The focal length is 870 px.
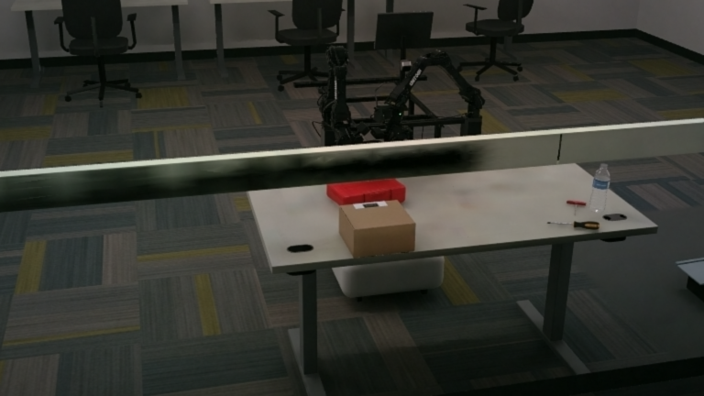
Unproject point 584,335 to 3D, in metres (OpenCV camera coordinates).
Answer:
(1.086, 0.640, 4.043)

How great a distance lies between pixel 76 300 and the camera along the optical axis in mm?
4304

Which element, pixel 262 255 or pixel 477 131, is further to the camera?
pixel 262 255

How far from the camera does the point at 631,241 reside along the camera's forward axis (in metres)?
4.967

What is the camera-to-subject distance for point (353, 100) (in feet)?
14.212

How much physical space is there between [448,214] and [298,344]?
0.961m

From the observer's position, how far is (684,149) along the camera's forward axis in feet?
10.723

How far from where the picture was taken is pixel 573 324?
162.37 inches

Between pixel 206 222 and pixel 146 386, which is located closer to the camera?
pixel 146 386

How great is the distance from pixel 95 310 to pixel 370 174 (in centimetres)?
190.0

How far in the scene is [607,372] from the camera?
360.8cm

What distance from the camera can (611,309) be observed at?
13.980 ft

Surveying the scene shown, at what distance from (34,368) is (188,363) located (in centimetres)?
66.1

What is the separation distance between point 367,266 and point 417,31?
3.727 ft

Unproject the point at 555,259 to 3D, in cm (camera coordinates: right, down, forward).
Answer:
(89.5, 27.3, 381.4)

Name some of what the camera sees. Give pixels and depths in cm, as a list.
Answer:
- clear water bottle [600,191]: 345.3 cm
- brown cardboard box [362,233]: 308.5 cm

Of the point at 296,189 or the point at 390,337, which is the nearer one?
the point at 296,189

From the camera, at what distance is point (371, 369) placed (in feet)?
12.366
